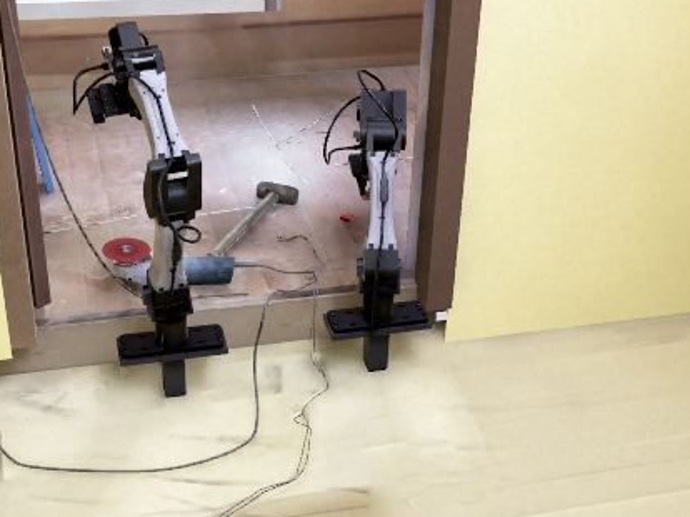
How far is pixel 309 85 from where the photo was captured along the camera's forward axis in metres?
3.53

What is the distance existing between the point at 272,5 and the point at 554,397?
1086 millimetres

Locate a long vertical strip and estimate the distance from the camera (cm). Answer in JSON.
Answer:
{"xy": [415, 195], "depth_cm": 256.6}

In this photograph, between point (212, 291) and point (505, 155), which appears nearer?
point (505, 155)

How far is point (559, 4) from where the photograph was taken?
90.35 inches

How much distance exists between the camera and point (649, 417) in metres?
2.47

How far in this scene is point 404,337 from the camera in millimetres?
2672

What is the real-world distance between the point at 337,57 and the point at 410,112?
336 millimetres

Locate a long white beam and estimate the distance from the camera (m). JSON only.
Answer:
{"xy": [40, 4], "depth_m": 2.710}

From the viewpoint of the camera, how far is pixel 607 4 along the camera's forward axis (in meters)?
2.32

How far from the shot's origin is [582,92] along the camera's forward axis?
7.907 feet

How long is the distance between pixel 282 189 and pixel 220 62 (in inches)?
28.79

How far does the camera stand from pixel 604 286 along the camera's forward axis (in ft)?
8.82

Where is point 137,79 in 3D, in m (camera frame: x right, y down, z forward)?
(-0.363, -0.313, 2.161)

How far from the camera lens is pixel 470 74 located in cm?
232.4

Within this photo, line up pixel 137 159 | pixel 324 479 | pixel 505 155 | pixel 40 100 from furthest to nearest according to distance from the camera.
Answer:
pixel 40 100
pixel 137 159
pixel 505 155
pixel 324 479

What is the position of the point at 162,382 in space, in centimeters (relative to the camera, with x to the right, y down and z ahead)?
(-37.2, 25.3, 251.3)

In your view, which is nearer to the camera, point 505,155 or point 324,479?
point 324,479

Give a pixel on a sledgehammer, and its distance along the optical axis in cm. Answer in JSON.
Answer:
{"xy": [279, 195], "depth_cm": 294.0}

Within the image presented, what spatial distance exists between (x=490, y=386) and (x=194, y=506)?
68.1cm
